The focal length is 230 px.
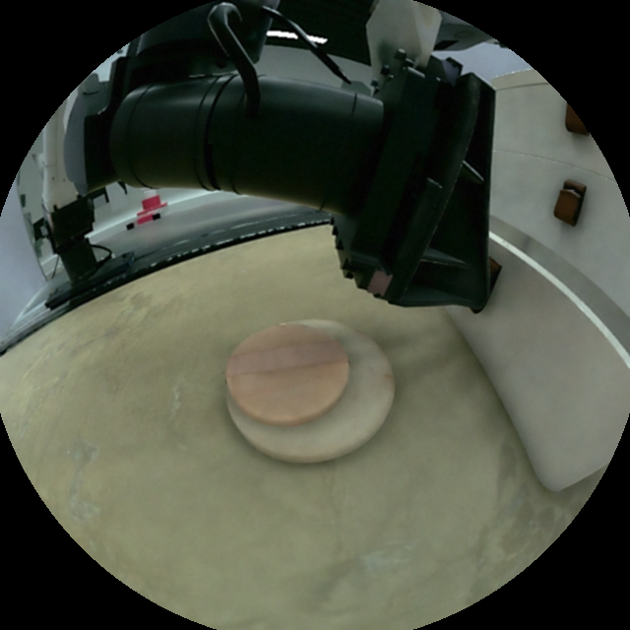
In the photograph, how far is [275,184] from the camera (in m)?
0.072

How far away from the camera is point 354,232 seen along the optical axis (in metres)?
0.069

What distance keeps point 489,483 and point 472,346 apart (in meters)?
0.097

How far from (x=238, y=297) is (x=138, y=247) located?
35.6cm

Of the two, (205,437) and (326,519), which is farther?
(205,437)

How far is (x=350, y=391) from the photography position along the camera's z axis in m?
0.103

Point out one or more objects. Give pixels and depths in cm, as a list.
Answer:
- small pink powder puff [281, 371]: 10.3 cm

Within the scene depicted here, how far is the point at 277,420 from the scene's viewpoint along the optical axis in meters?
0.085

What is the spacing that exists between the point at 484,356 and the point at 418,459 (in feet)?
0.277

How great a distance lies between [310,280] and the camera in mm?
217

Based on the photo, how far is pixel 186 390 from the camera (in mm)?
118

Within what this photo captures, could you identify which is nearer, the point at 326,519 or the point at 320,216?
the point at 326,519

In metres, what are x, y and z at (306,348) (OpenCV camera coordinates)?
(-0.004, 0.017, 0.112)

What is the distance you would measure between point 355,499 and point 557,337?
0.118 m

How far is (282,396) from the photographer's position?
9.2cm

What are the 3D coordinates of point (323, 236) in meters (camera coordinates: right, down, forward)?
(0.012, -0.115, 0.322)

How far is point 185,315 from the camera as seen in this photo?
0.178 m
